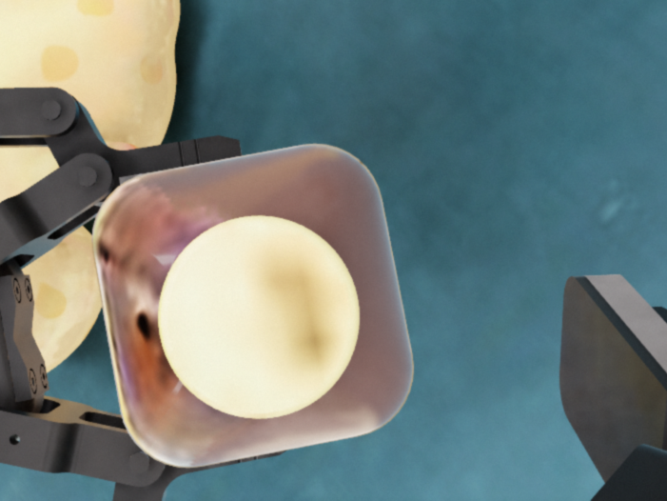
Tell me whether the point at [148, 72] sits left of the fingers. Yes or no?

yes

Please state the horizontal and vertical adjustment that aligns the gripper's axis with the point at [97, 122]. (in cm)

left: 7 cm, then down: 3 cm

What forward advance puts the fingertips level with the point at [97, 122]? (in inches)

10 in

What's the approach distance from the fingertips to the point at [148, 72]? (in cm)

28 cm

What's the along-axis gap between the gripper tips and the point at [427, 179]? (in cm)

23 cm

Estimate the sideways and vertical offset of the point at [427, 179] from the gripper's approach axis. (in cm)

right: 6 cm, then down: 4 cm

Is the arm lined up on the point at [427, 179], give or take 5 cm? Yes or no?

no

